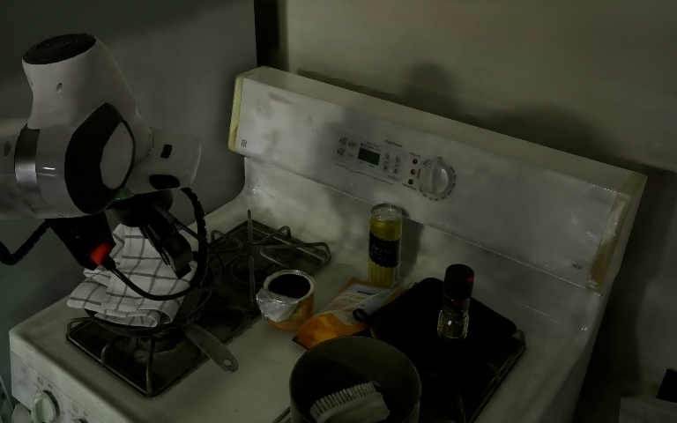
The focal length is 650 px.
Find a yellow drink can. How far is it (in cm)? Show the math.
Position in the image: (385, 258)
Edges: (383, 284), (385, 203)
Apparent size = sqrt((385 - 383)**2 + (284 - 203)**2) = 81 px
Real size ~ 14.5 cm
Depth = focal length * real size / apparent size = 650 * 14.5 / 81 = 116.4 cm
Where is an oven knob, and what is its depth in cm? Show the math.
Position in the image: (434, 176)
Edges: (427, 164), (442, 192)
Apparent size = sqrt((442 - 427)**2 + (192 - 164)**2) = 32 px
Real size ~ 5.3 cm
Depth = focal length * real size / apparent size = 650 * 5.3 / 32 = 107.7 cm
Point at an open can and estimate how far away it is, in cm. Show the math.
Position in the image: (285, 313)
Edges: (285, 269), (285, 332)
Apparent size = 332 - 269 = 63 px
Real size ~ 10.5 cm
Depth = focal length * real size / apparent size = 650 * 10.5 / 63 = 108.3 cm
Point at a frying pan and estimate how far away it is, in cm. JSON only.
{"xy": [219, 353], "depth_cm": 86.6}
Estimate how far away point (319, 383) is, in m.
0.902
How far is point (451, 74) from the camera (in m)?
1.241
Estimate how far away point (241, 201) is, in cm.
139.1
